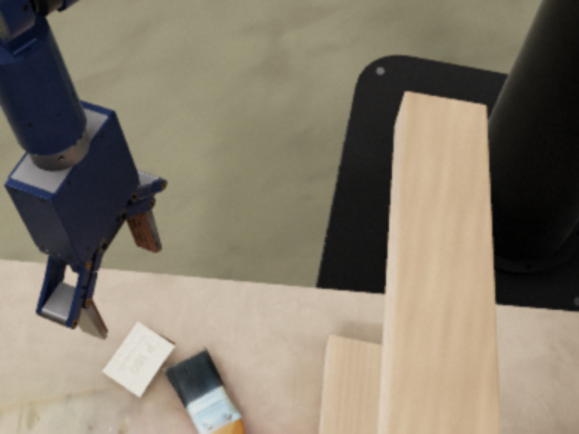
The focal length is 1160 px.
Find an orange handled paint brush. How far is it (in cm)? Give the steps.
Pixel: (210, 418)
Edges: (187, 408), (225, 389)
Apparent size = √((225 − 187)² + (408 − 389)²) = 42 px
Physical size ≈ 3.7 cm
Depth = focal length × physical size / apparent size = 1160 × 3.7 / 42 = 102.2 cm
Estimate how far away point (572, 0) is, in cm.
111.2
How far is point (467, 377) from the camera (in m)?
0.551
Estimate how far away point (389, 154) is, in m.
1.636
